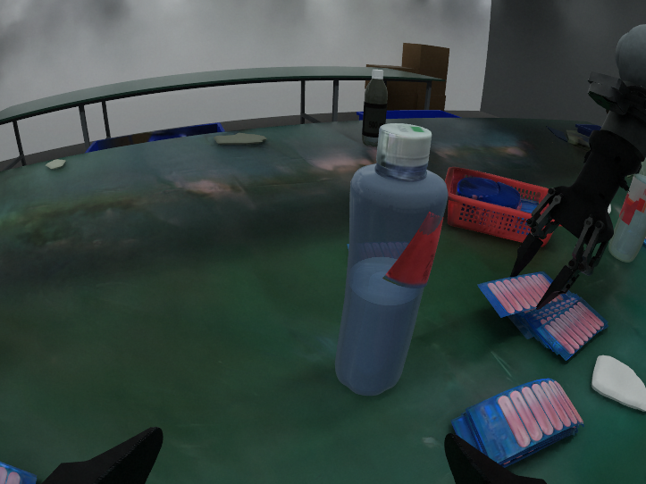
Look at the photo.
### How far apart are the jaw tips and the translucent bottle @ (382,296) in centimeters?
13.7cm

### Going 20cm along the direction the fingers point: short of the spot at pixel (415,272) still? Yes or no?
No

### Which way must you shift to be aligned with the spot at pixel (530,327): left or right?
Right

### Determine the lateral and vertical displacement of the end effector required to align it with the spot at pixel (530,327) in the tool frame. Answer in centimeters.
25.2cm to the right, then 7.9cm down

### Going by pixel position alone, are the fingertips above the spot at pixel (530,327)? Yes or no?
No

